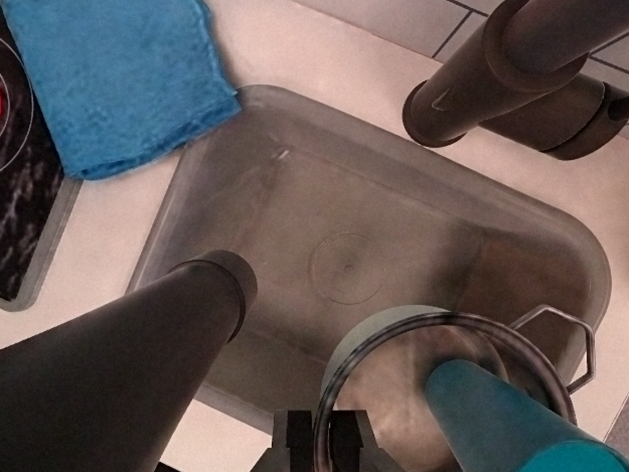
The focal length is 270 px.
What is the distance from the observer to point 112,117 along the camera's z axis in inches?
5.19

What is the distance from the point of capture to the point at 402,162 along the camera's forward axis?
147 millimetres

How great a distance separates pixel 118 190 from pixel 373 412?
181 mm

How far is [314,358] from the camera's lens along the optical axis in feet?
0.741

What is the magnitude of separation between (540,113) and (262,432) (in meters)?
0.207

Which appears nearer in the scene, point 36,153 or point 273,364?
point 36,153

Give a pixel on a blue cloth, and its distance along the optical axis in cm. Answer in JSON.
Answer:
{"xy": [121, 56], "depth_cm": 12.7}

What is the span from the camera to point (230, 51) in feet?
0.460

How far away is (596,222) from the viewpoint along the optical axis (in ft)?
0.514

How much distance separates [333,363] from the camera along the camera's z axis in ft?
0.403

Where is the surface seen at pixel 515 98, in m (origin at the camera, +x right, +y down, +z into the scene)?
(0.064, -0.045, 0.088)

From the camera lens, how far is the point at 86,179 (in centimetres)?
14.0

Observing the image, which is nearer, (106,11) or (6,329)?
(106,11)

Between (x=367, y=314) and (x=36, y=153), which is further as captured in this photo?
(x=367, y=314)

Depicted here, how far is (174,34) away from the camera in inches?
5.13

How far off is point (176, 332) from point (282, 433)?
0.085 m

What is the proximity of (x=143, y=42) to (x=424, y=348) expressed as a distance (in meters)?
0.213

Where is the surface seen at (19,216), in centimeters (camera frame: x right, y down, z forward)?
(-17.4, -1.2, 14.4)
